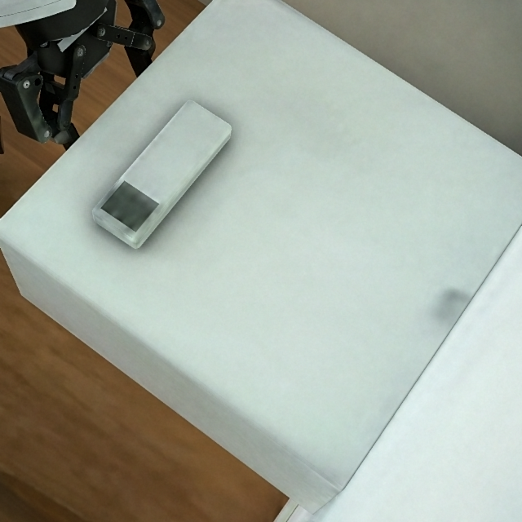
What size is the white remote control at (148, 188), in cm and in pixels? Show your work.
True size ≈ 12.2 cm
Endpoints: (112, 233), (212, 113)
Size in the image = √((212 − 112)² + (233 − 113)²) = 156 px
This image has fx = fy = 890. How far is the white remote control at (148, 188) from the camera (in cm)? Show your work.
Depth = focal length × true size ÷ size in the image = 890 × 12.2 ÷ 156 = 69.6 cm
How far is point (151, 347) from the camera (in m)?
0.627
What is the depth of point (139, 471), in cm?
121.2
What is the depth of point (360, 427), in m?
0.616
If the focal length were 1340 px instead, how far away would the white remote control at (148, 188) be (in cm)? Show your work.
Depth = focal length × true size ÷ size in the image = 1340 × 12.2 ÷ 156 = 104.8 cm
